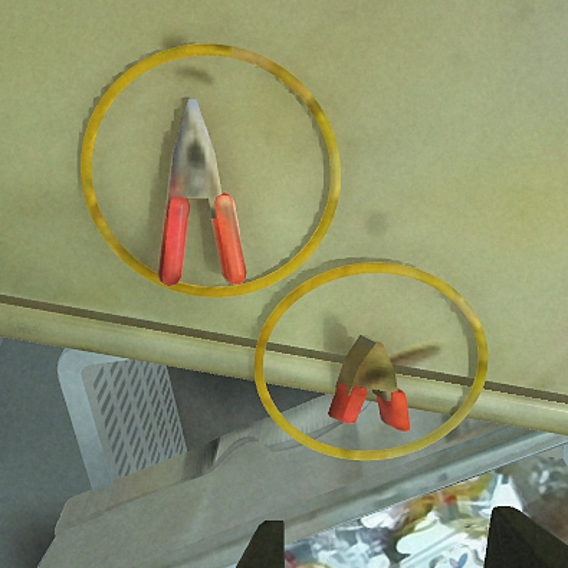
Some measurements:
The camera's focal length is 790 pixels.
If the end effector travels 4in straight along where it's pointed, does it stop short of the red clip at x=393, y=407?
No
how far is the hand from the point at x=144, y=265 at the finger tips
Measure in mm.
71
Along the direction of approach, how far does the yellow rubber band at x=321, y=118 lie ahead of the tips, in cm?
5.4
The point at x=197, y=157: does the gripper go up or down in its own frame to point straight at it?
up
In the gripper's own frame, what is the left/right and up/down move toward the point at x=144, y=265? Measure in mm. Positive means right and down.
-41, -20
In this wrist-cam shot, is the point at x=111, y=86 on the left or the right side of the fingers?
left
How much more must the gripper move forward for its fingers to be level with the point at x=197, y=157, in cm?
5.2
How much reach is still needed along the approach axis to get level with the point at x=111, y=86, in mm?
54
